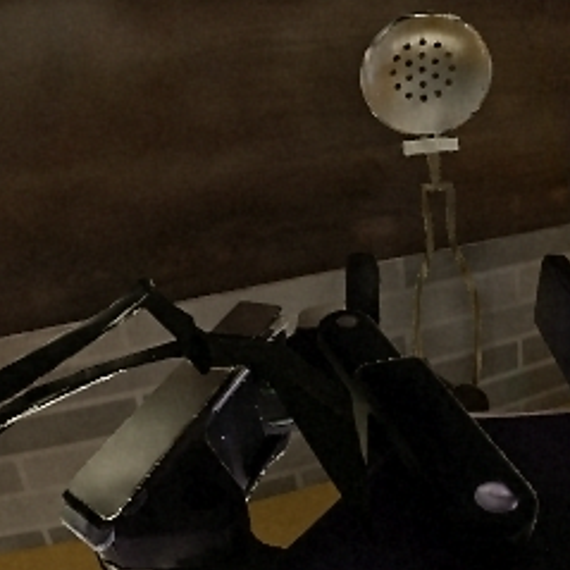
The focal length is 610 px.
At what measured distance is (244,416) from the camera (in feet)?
0.374

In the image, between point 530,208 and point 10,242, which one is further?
point 530,208

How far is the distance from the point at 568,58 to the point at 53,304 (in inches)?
10.48

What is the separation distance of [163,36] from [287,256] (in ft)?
0.340

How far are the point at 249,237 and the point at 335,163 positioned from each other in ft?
0.156

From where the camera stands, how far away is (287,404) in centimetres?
7.7

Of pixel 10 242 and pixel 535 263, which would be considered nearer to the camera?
pixel 10 242

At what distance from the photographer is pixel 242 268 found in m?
0.252

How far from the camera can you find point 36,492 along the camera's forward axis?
8.86 inches

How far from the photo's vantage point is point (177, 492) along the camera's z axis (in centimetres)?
8.0

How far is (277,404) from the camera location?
0.120 meters

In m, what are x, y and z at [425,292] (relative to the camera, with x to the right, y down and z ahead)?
(0.058, 0.003, 0.247)

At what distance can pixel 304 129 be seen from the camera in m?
0.246

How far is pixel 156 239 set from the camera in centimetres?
24.1

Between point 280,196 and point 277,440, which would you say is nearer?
point 277,440

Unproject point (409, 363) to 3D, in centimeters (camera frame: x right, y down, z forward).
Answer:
(2.1, 1.3, 10.0)

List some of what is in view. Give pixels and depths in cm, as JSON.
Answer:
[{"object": "silver hanging utensil", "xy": [475, 79], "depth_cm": 19.3}]

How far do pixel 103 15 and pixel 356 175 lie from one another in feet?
0.409
